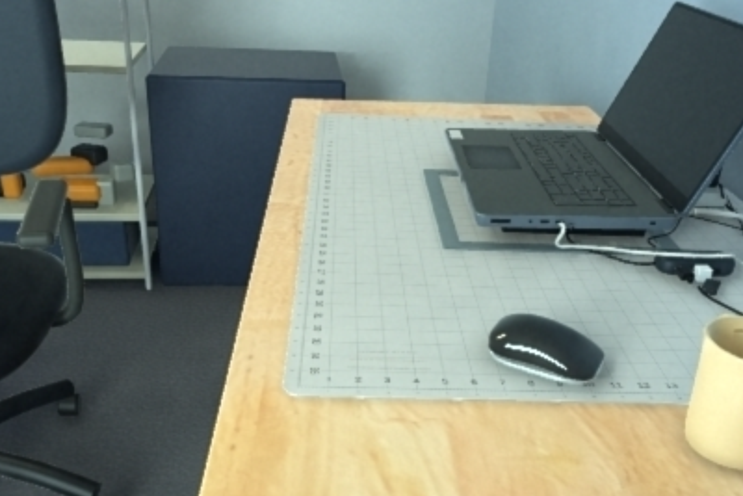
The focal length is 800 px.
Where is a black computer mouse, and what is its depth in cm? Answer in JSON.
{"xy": [508, 344], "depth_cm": 71.9}
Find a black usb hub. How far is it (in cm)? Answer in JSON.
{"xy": [684, 268], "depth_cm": 91.5}
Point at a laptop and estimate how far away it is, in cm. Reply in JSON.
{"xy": [688, 130], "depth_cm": 102.8}
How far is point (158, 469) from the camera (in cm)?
170.0
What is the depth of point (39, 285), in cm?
144.8
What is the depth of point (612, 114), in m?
1.270
